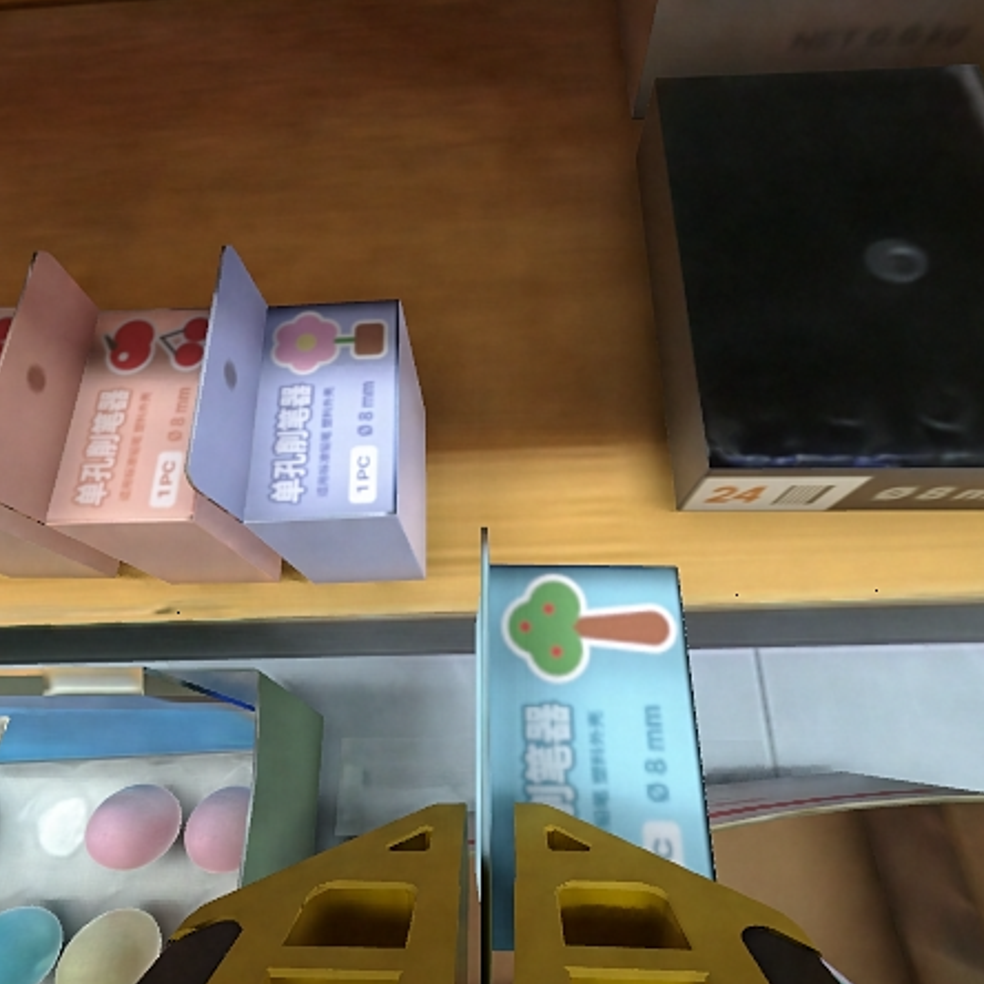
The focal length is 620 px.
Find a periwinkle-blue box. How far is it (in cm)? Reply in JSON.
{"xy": [282, 397], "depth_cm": 14.1}
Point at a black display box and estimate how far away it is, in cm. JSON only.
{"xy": [967, 366], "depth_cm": 16.3}
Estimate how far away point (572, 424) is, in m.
0.20
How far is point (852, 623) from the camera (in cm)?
23.1
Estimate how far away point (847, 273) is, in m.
0.18
